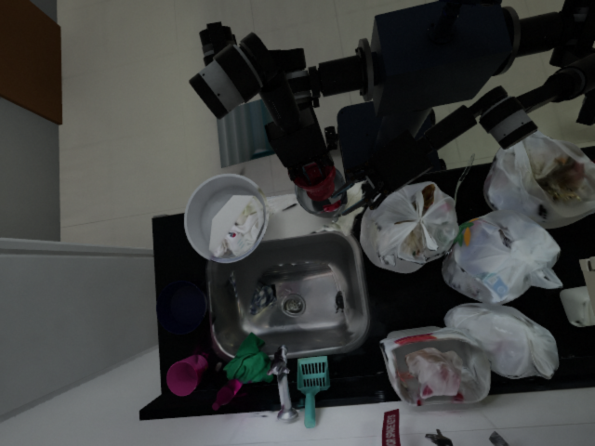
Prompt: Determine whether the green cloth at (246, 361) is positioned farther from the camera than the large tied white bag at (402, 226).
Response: Yes

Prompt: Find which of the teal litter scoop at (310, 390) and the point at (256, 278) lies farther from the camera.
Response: point at (256, 278)

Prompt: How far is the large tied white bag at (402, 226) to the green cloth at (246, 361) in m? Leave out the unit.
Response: 0.608

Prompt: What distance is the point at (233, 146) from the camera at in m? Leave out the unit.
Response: 1.989

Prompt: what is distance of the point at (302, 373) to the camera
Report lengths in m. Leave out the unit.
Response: 0.873

